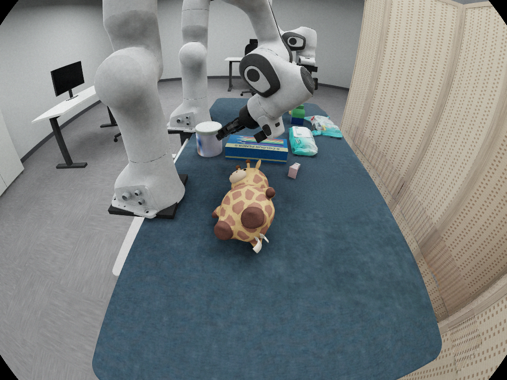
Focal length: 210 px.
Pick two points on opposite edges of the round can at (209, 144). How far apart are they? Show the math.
True span: about 9.0 cm
Opposite edges: (197, 144), (222, 144)
Span in pixels = 222 - 197 = 25 px
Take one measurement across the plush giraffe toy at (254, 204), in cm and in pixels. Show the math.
True span: about 11.1 cm
Opposite edges: (226, 194), (274, 212)
Span in pixels = sqrt((274 - 226)^2 + (212 - 194)^2) = 51 px
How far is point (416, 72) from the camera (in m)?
0.84
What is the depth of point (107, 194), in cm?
158.7
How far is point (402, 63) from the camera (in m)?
0.88
